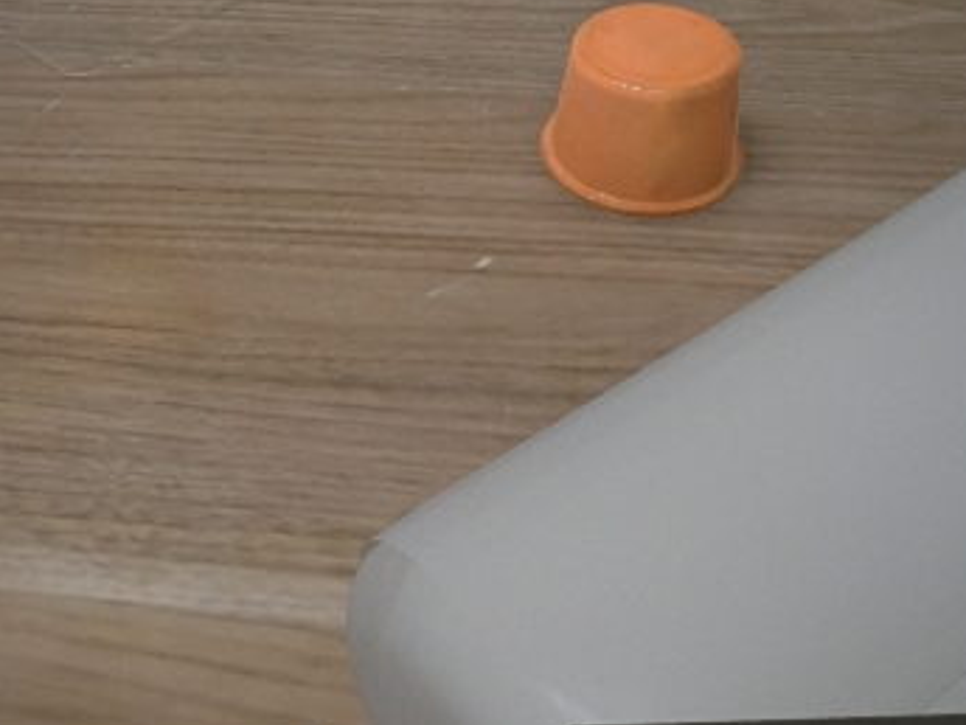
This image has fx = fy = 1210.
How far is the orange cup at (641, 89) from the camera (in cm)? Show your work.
Real size ≈ 6.4 cm
Endpoints: (641, 3), (641, 216)
Size in pixels = 216 - 3 = 213 px
Distance = focal length · real size / size in pixels = 1210 · 6.4 / 213 = 36.4 cm
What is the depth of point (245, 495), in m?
0.280
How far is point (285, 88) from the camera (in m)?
0.397
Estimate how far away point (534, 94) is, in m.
0.395
